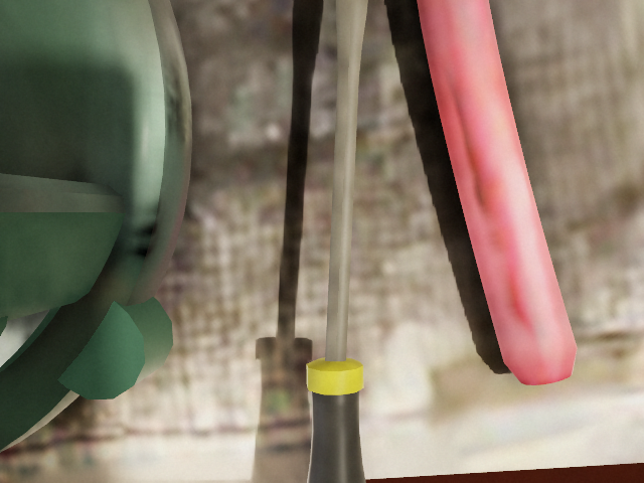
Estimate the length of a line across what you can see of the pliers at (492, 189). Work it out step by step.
Physical span ≈ 1.0 cm
Opposite edges: (460, 198), (529, 180)
Apparent span = sqrt((529 - 460)^2 + (198 - 180)^2) = 71 px
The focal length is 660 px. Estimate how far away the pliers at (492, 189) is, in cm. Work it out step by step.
Distance = focal length * physical span / apparent span = 660 * 1.0 / 71 = 9.3 cm
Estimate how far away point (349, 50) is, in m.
0.093
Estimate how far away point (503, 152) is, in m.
0.095
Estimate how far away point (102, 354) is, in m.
0.098
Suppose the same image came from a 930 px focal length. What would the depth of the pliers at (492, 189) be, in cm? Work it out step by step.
Distance = focal length * physical span / apparent span = 930 * 1.0 / 71 = 13.1 cm
